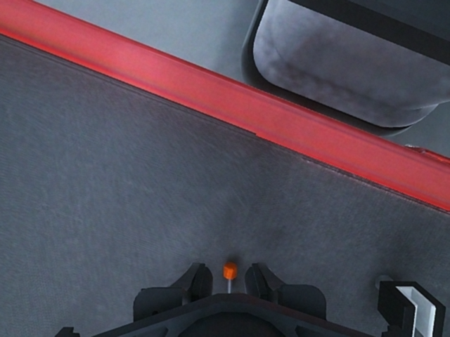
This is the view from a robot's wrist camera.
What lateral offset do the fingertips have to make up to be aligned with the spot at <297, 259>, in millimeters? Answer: right 60 millimeters
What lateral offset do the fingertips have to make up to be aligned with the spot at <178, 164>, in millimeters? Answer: left 41 millimeters
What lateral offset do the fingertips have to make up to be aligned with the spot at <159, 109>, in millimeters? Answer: left 55 millimeters
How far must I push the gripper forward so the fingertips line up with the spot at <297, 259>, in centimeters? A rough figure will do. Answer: about 2 centimeters
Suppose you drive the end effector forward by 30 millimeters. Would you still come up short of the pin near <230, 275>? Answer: no
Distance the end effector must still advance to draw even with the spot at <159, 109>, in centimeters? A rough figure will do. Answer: about 1 centimeter
